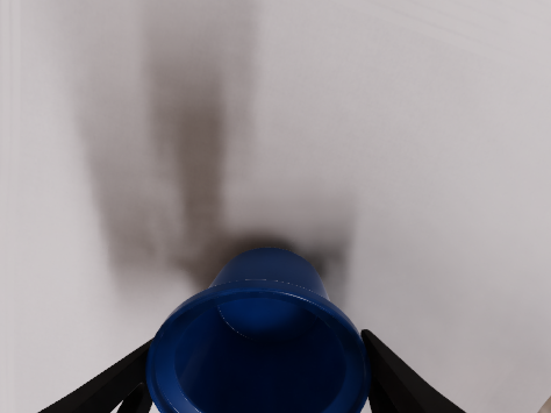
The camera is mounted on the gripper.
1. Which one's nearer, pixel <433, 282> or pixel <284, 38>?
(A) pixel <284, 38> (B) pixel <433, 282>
A
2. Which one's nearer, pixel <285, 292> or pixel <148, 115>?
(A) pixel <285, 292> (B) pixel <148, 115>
A
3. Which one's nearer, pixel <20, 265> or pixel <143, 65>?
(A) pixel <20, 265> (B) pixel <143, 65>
B
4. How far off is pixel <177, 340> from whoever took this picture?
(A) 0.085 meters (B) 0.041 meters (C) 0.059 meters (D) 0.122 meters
A
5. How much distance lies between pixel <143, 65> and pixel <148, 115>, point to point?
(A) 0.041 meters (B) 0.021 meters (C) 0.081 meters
B
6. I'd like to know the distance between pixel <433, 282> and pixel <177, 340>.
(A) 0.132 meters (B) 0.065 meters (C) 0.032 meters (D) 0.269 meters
A
